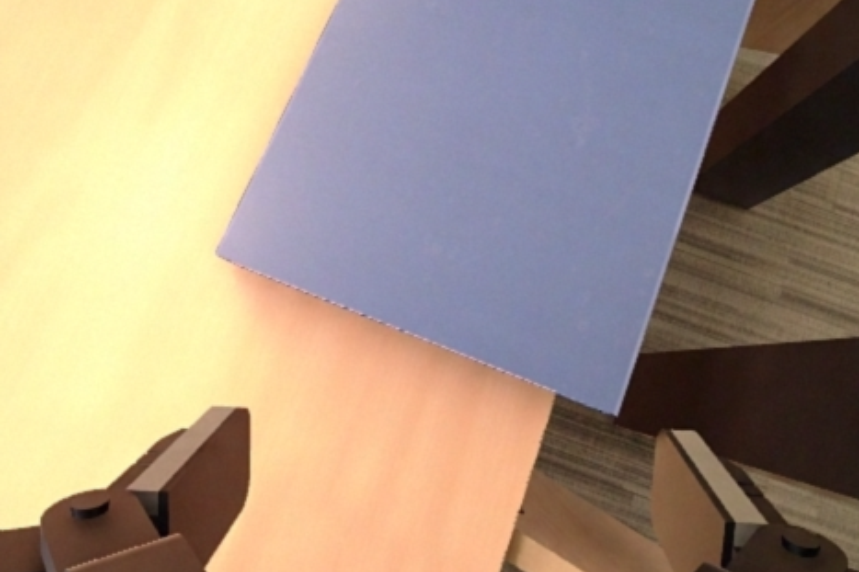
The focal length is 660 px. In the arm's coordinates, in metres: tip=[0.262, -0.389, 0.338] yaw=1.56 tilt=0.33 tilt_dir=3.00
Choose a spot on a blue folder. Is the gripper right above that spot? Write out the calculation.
Blue folder: pixel (609, 43)
Where the gripper would land: (440, 399)
Gap right in the image ≈ 0.090 m
Gap up in the image ≈ 0.214 m
Image right, in the arm's axes = (cos(yaw), sin(yaw)) = (cos(1.56), sin(1.56)) = (0.011, 1.000)
Image up, in the arm's axes = (-sin(yaw), cos(yaw)) = (-1.000, 0.011)
Move = gap right × image right + gap up × image up = 0.090 × (0.011, 1.000) + 0.214 × (-1.000, 0.011) = (-0.213, 0.092) m
New position = tip + move = (0.262, -0.389) + (-0.213, 0.092) = (0.049, -0.297) m
Length of the move = √((-0.213)² + 0.092²) = 0.232 m
Lined up (within 0.02 m)? 0.232 ≥ 0.02, so no
